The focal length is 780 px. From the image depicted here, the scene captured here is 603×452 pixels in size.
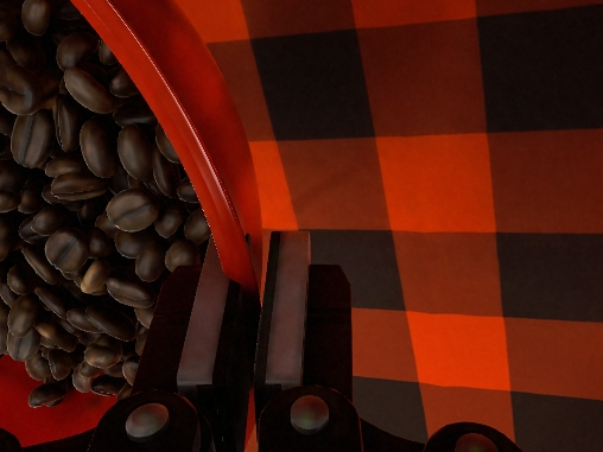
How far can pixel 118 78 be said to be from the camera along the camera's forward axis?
149 mm

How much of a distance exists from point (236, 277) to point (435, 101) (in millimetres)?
161

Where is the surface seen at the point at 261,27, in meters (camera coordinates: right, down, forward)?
(-0.014, -0.069, 0.272)

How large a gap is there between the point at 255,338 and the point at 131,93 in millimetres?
58

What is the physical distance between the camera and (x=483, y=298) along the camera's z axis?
299mm

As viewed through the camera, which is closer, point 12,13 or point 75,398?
point 12,13

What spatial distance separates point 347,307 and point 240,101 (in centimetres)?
18.7

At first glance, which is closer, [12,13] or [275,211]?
[12,13]

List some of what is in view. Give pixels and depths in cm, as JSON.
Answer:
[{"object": "red bowl", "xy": [154, 30], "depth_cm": 11.8}]

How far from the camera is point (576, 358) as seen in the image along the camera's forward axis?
29.8 centimetres

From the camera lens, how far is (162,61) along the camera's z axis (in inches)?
4.52

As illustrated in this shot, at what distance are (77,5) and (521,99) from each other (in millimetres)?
177

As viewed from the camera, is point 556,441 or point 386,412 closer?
point 556,441

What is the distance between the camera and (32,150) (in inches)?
6.31

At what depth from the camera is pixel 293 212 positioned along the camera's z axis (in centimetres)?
31.3

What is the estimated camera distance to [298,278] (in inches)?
4.65

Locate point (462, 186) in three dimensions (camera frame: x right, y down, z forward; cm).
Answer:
(5.7, -1.4, 27.5)

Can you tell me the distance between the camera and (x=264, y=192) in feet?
1.026
